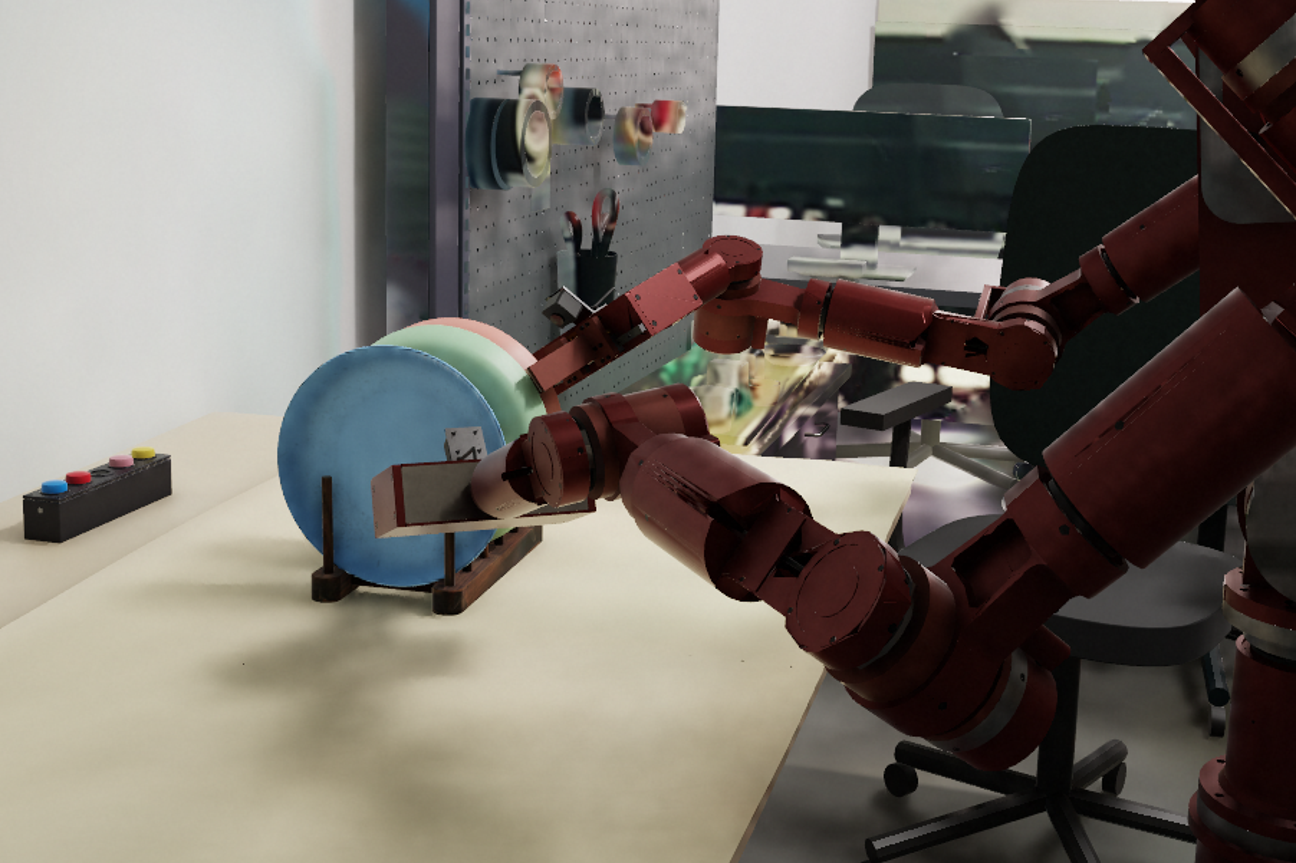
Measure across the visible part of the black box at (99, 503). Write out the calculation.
Real size ~ 5.1 cm
Edge pixels: (87, 471), (107, 522)
Size in the image = sqrt((107 - 87)**2 + (522 - 471)**2) = 55 px
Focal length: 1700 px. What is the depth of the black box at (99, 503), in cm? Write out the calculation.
Depth = focal length * real size / size in the image = 1700 * 5.1 / 55 = 157.6 cm
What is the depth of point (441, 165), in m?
2.311
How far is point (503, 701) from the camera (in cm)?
115.1
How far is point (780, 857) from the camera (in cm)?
259.9
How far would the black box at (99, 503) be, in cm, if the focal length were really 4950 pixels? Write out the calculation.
Depth = focal length * real size / size in the image = 4950 * 5.1 / 55 = 459.0 cm
